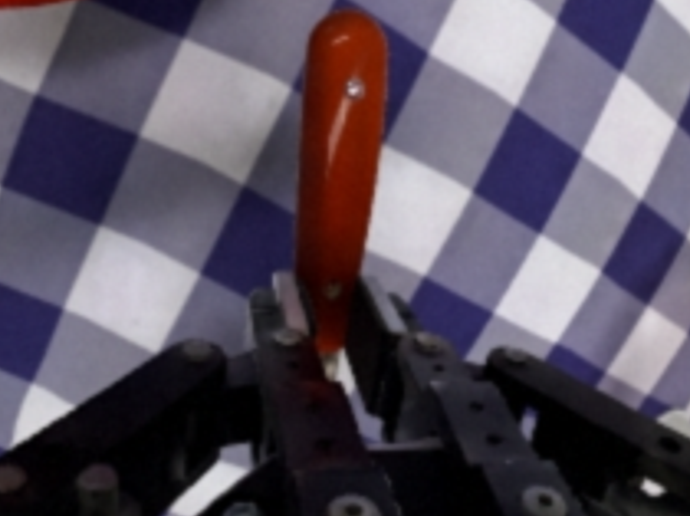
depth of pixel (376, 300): 0.15m.
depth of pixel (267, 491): 0.08m.
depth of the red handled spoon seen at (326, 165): 0.15m.
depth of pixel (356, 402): 0.29m.
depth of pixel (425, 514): 0.08m.
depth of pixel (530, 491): 0.08m.
